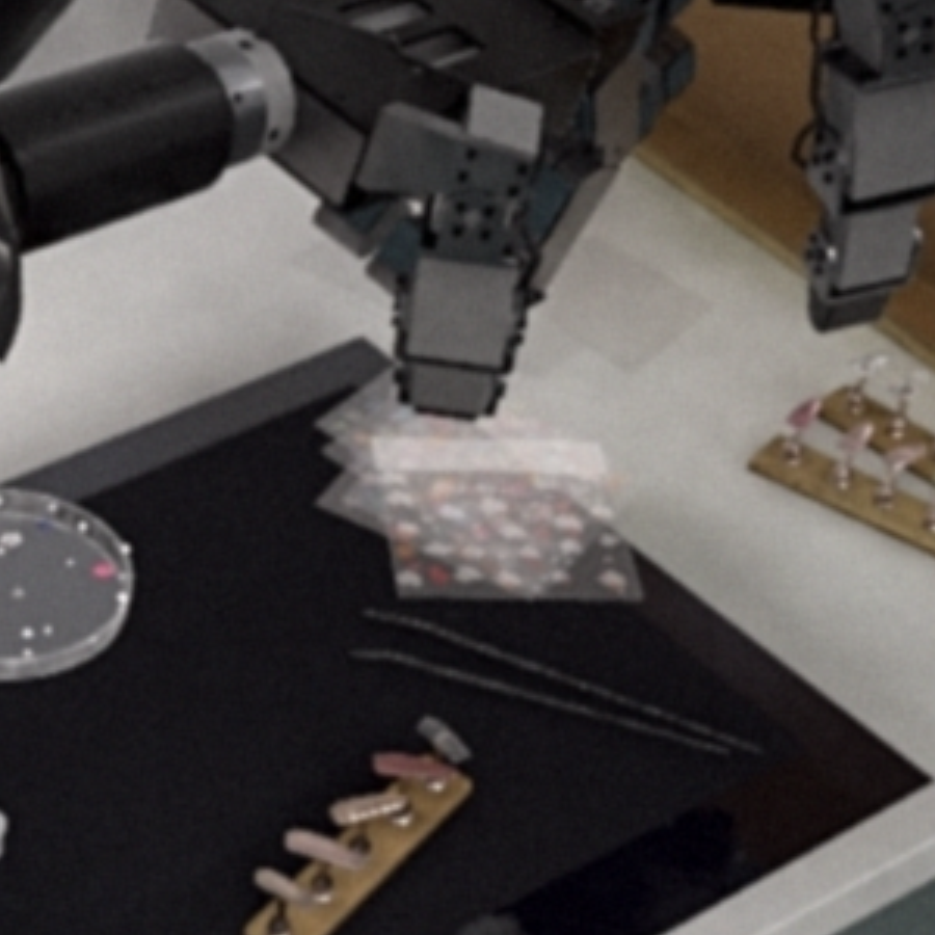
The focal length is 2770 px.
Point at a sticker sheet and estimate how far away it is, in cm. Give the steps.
Position in the image: (562, 550)
Endpoints: (386, 517), (620, 517)
Size in pixels = 620 − 386 = 234 px
Actual size ≈ 9.7 cm
Depth = focal length × actual size / size in pixels = 2770 × 9.7 / 234 = 114.8 cm
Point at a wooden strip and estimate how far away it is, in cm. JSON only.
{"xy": [425, 786], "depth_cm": 100.0}
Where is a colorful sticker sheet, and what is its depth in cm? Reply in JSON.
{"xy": [356, 416], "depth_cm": 117.5}
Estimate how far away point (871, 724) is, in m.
1.050
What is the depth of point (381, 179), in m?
0.880
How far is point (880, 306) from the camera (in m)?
1.010
